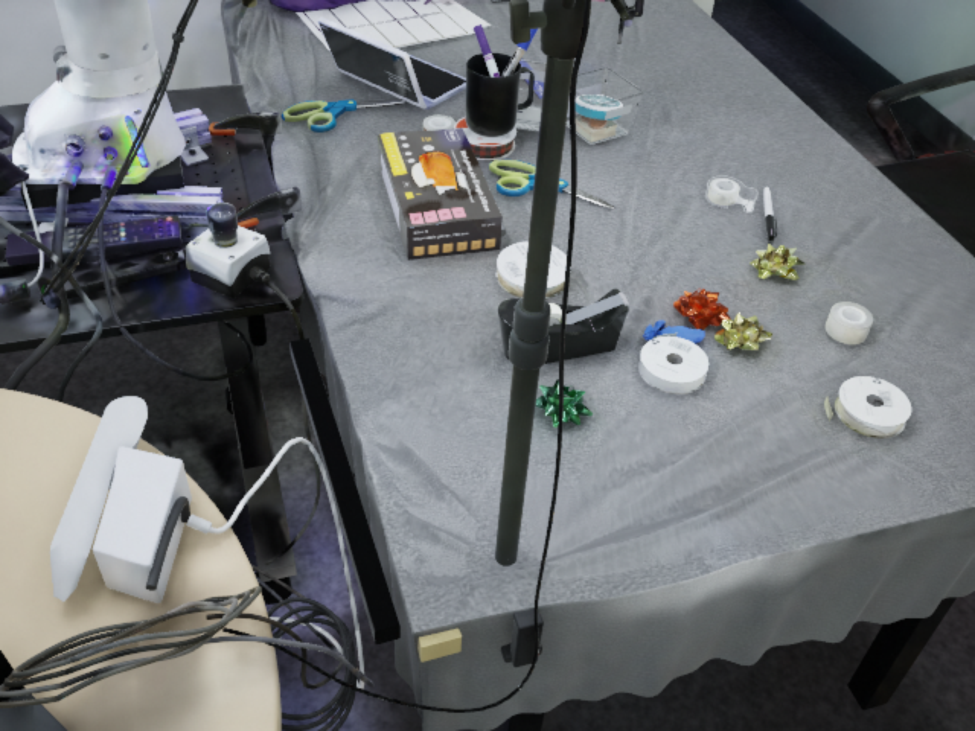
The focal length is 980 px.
Now determine: the white ribbon spool at (x=661, y=367) or the black mug at (x=482, y=93), which is farther from the camera?
Answer: The black mug.
how far apart the clear container at (x=629, y=98) and the white ribbon spool at (x=661, y=367)
Report lengths in feet. No need to be exact.
Answer: 2 feet.
What's the length of the vector from the black tape dispenser at (x=596, y=334) to the black glove box at (x=422, y=212) (feet)? No need to be exact.
Answer: 1 foot.
Does the black glove box at (x=422, y=212) fit in 0.2 feet of space side to side? Reply YES or NO.
Answer: NO.
What's farther from the viewpoint: the clear container at (x=629, y=98) or the black tape dispenser at (x=596, y=334)?
Answer: The clear container.
What is the depth value of the black glove box at (x=422, y=212) (feet)? No need to be exact.
Answer: 4 feet.
Does a 0.15 feet opening suffice to grasp the white ribbon spool at (x=661, y=367) across its width? Reply YES or NO.
Answer: NO.
